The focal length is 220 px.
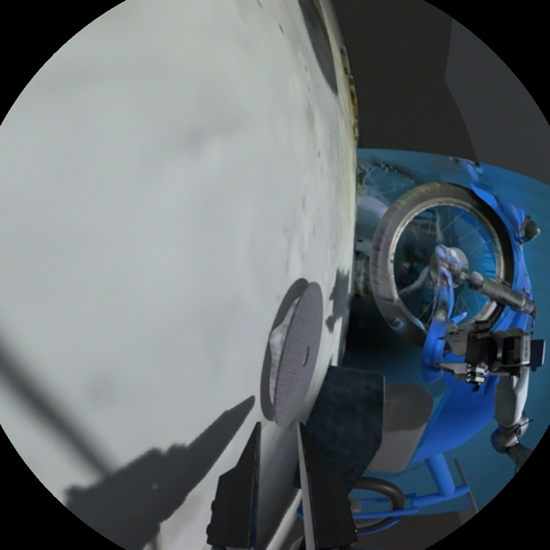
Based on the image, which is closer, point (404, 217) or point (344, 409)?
point (344, 409)

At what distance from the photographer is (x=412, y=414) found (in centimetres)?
50.5

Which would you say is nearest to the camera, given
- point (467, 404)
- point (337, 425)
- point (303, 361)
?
point (303, 361)

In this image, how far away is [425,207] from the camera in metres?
0.547

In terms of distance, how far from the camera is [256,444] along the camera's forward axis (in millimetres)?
64

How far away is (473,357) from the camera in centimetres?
18.5

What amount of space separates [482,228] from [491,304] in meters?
0.306

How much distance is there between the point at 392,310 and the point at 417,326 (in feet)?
0.353

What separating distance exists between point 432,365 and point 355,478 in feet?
1.416

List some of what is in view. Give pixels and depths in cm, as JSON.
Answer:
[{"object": "blue motorcycle", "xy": [402, 414], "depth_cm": 51.9}, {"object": "grey grinding disc", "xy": [298, 333], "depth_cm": 11.6}]

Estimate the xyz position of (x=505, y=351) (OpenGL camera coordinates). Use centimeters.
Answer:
(30.9, -10.2, -15.6)

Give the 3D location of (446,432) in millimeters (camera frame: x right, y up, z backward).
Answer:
(639, -585, -464)

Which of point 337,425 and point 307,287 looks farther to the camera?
point 337,425

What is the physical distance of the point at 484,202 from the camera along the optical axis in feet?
1.411

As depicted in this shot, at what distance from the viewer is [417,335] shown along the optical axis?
1.841 feet

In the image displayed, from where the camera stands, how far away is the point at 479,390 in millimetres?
431

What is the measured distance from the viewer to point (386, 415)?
550mm
